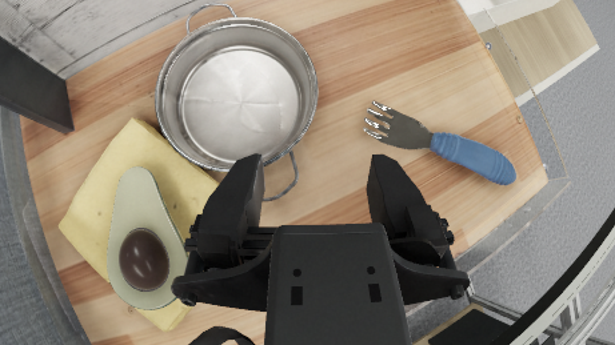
Prompt: Is the fork at <467, 153> less than 300 millimetres away from the gripper tips or not?
Response: Yes

Prompt: Tell me whether the jaws would still fall short of the surface at <135, 43> once pushed 80 millimetres along their axis.
Response: Yes

Prompt: Give me the side offset to the silver metal pot at <231, 64>, measured from the fingertips. Use mm.
Response: left 56

Prompt: How far must the fingertips go to be at the surface at <39, 17> in mm? Just the number.
Response: 191

Prompt: Does the end effector need a leftward or rightward shift to align with the surface at <58, 12>?
Response: left

Prompt: How much do the fingers need to go left or right to get in line with the surface at <135, 43> in mm?
Response: left 136

Prompt: Along the approach vector, what's the offset from the TCP to the silver metal pot at <231, 64> in mm? Just the number.
Response: 90

Prompt: Advance the TCP 100 millimetres along its approach direction: would it remain short of the surface at <58, 12>?
Response: No

